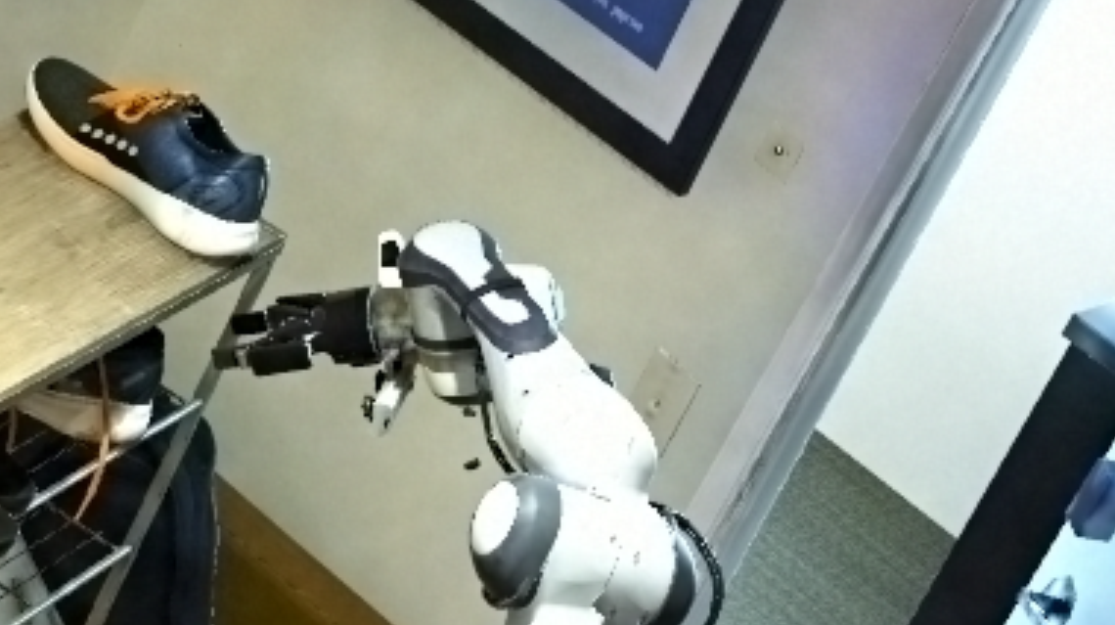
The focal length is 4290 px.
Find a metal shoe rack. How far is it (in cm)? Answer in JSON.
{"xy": [13, 227], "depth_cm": 419.4}
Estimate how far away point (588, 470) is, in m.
3.833
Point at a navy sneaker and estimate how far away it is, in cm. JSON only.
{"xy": [156, 148], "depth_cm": 428.6}
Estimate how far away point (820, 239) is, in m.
4.872
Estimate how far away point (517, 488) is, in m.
3.776
